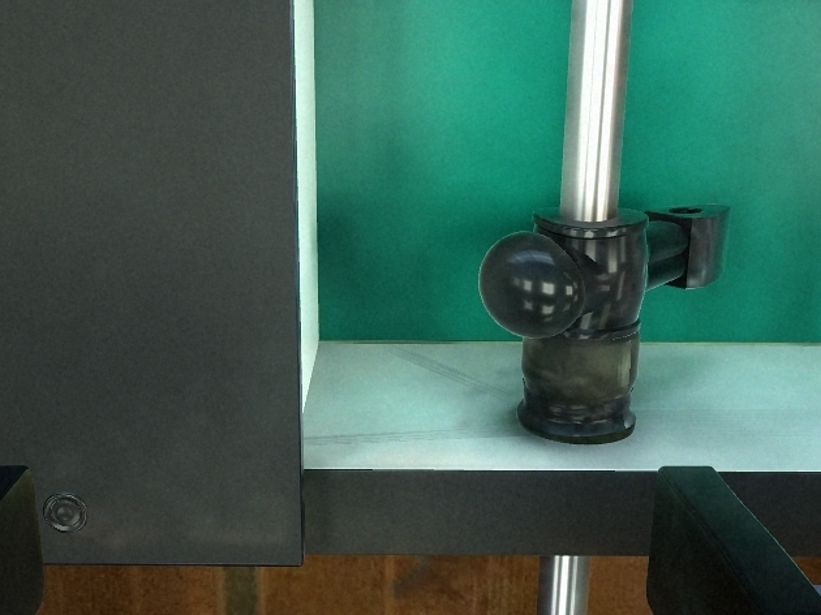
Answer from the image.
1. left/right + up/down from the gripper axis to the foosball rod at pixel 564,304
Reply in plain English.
The move is 5.2 cm right and 0.3 cm up.
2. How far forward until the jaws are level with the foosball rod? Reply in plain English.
Approx. 9.9 cm.
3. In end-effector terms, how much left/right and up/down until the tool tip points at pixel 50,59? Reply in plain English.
The offset is 7.0 cm left and 6.4 cm up.
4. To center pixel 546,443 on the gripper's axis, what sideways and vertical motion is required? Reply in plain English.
To center pixel 546,443 on the tool axis, the gripper moves 5.2 cm right and 4.1 cm down.
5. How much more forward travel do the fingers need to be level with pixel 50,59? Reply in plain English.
8.8 cm forward.
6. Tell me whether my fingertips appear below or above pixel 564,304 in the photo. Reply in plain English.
In the photo, the fingertips are below pixel 564,304.
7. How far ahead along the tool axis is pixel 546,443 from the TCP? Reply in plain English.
I'd say 11.3 cm.
